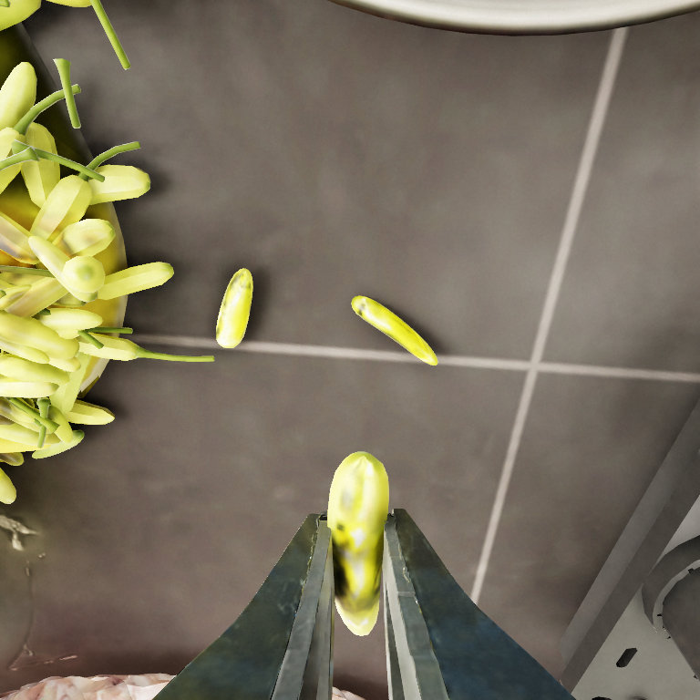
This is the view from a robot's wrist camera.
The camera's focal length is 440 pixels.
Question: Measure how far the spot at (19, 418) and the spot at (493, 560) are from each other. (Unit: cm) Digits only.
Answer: 24.5

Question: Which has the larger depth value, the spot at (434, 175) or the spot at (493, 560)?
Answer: spot at (493, 560)

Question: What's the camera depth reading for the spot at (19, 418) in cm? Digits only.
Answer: 18.3

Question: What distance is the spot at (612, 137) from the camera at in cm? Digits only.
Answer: 16.1

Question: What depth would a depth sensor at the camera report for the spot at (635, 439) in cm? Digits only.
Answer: 21.2

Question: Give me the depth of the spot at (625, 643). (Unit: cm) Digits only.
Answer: 20.7

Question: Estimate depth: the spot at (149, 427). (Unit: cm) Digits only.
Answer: 21.7

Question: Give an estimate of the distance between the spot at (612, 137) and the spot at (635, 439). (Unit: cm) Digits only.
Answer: 13.9

